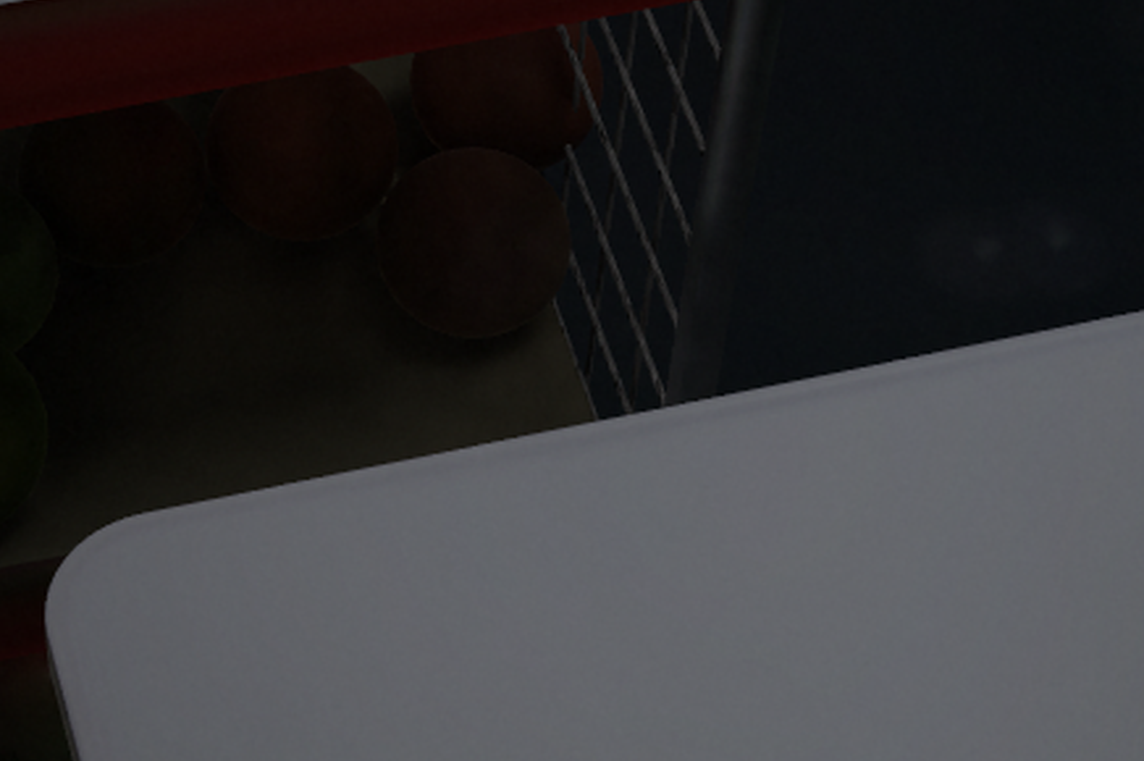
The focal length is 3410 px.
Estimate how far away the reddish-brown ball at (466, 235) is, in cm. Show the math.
True size ≈ 7.7 cm
Endpoints: (404, 173), (542, 311)
Apparent size = √((542 - 404)² + (311 - 173)²) = 195 px
Distance from the camera = focal length · true size / apparent size = 3410 · 7.7 / 195 = 134.7 cm
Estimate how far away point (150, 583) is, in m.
0.895
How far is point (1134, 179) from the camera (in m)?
2.051
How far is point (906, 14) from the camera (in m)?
2.120
